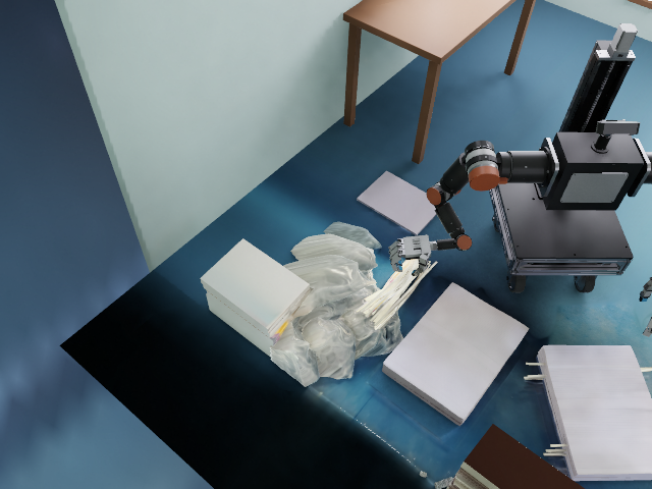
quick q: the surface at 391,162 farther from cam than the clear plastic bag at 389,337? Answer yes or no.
yes
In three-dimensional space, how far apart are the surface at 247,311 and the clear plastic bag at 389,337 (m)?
0.67
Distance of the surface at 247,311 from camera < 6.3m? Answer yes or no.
yes
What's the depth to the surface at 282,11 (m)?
2.81
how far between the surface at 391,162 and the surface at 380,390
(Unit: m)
1.43
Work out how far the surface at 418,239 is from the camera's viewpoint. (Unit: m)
2.75
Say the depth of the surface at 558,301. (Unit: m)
2.97
